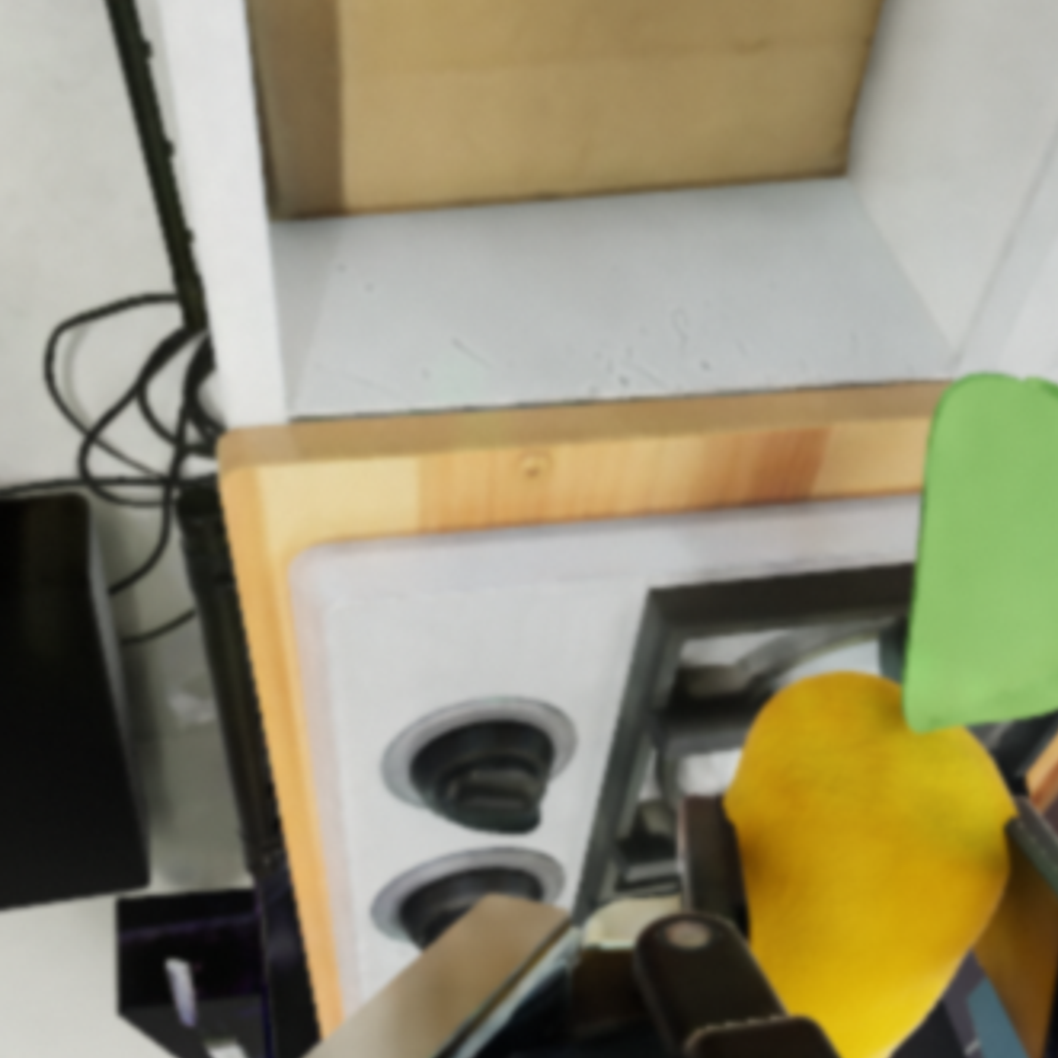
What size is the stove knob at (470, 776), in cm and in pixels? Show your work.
True size ≈ 3.5 cm
Opposite edges: (409, 776), (549, 776)
Size in pixels = 549 − 409 = 140 px
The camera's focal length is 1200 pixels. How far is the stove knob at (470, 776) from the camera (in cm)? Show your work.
Distance from the camera = focal length × true size / size in pixels = 1200 × 3.5 / 140 = 30.0 cm
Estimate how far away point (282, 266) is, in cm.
26.2
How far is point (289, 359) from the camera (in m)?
0.244
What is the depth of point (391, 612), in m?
0.251
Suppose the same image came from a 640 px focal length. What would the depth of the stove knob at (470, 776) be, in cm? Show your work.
Distance from the camera = focal length × true size / size in pixels = 640 × 3.5 / 140 = 16.0 cm
